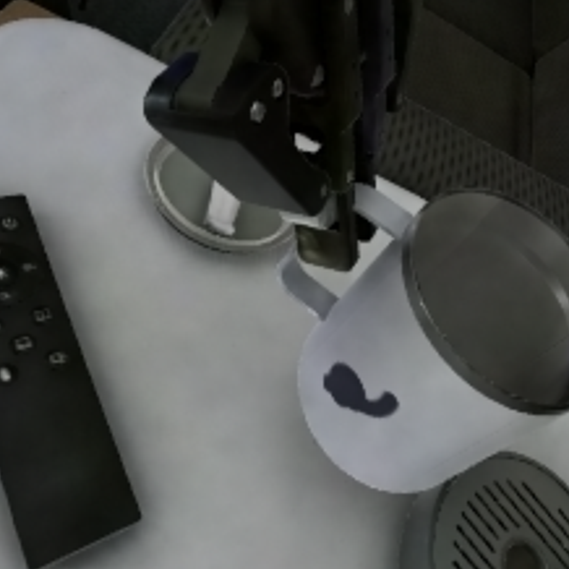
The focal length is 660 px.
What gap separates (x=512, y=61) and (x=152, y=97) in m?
1.158

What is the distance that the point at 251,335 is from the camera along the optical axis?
344mm

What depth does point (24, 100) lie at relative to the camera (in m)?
0.365

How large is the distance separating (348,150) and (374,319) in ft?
0.197

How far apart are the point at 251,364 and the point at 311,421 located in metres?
0.069

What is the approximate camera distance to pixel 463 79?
996 mm

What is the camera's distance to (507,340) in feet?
0.934

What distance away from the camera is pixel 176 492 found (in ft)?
0.969

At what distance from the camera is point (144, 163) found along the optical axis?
0.373 metres

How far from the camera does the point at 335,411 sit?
0.847ft

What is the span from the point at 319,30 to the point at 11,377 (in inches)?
7.15

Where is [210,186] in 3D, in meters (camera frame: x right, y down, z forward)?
(-0.038, -0.056, 0.377)

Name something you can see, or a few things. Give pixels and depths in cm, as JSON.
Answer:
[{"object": "white mug", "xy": [418, 369], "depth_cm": 21.3}, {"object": "black remote control", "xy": [66, 518], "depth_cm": 26.4}]

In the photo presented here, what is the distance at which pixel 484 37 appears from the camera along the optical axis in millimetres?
1139

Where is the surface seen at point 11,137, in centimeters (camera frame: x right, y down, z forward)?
(-13.0, -7.5, 35.1)
